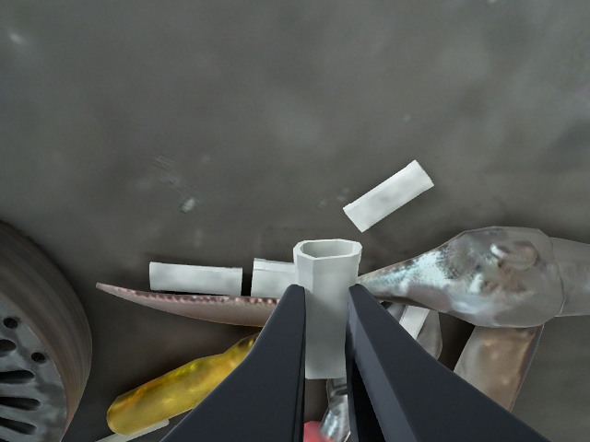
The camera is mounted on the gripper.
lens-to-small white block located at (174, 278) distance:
19 centimeters.
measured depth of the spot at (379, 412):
7 centimeters.
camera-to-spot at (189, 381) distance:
20 centimeters.
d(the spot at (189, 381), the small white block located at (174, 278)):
4 centimeters.
